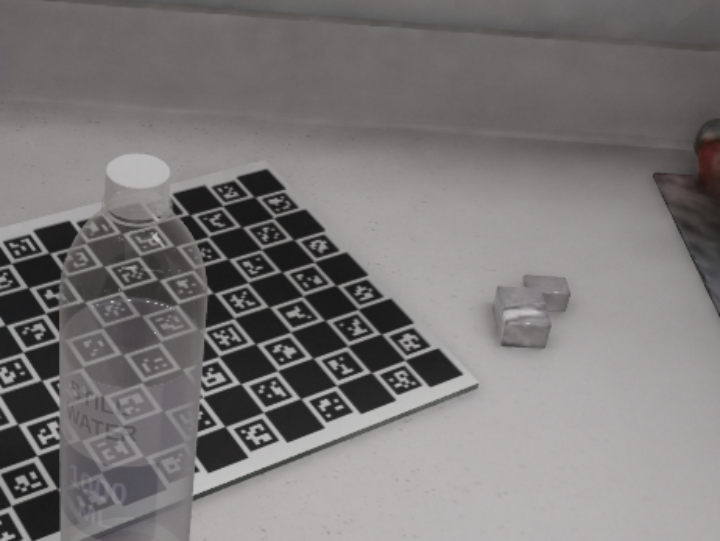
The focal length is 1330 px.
The water bottle seen at <125, 512> lies at roughly 69 centimeters from the camera.
In camera coordinates, point <487, 175> has a depth of 120 centimeters.
Taking depth into account, the water bottle seen at <125, 512> and the small grey blocks seen at <535, 304> are 43 centimeters apart.
